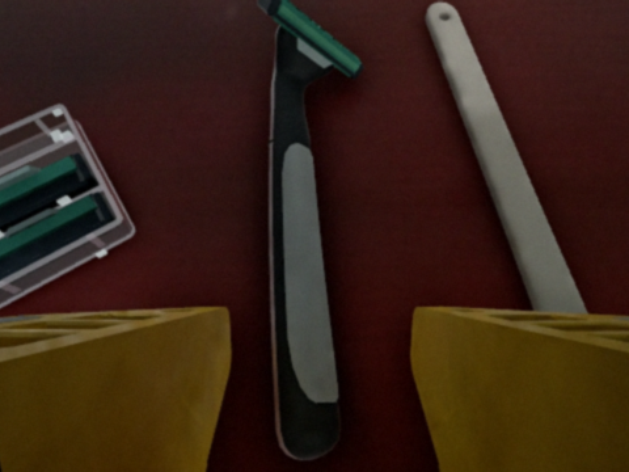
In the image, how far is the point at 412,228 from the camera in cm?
11.6

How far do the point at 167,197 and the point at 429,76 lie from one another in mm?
99

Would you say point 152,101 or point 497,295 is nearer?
point 497,295

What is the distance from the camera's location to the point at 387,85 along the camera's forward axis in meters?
0.14

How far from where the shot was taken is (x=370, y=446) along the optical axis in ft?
0.30

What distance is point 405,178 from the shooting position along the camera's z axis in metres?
0.12

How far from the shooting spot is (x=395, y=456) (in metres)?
0.09

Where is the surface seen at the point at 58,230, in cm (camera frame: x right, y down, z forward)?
(-7.1, -0.2, 10.9)

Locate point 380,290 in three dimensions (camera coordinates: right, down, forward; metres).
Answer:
(0.018, 0.015, 0.108)

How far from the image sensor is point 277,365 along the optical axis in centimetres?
8.8

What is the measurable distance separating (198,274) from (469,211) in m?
0.08

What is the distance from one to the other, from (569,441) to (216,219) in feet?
0.33

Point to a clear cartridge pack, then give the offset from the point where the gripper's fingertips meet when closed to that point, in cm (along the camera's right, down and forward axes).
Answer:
[37, 138], offset (-9.0, -5.2, 4.1)

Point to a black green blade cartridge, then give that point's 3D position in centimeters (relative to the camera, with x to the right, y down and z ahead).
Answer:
(308, 39), at (-0.2, -5.9, 11.8)

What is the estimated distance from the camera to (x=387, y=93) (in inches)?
5.43

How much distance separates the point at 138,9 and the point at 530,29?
0.503 ft

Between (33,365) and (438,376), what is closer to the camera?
(33,365)

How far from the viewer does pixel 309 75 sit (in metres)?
0.13

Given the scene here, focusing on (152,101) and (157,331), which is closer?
(157,331)

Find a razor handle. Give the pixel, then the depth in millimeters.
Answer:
(292,252), 97 millimeters
